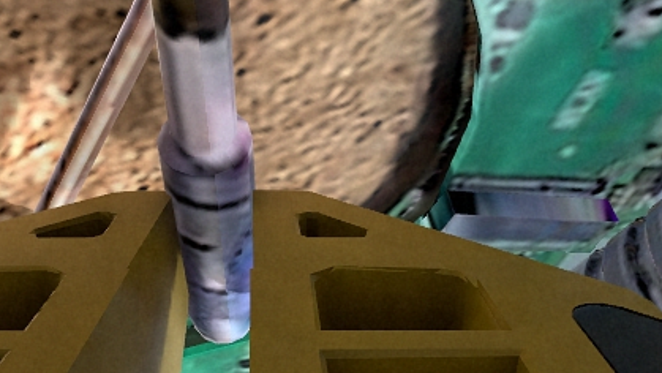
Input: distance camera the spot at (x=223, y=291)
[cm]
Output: It's roughly 9.1 cm from the lens.
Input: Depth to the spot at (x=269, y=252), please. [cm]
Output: Approximately 6.9 cm.
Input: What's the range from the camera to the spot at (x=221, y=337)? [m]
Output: It's roughly 0.099 m from the lens.
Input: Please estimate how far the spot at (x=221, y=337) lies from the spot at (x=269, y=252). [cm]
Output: I'd say 3.3 cm.
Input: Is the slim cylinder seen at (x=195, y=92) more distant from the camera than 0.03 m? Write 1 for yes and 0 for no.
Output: 1
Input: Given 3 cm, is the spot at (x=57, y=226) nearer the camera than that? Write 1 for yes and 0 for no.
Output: 0
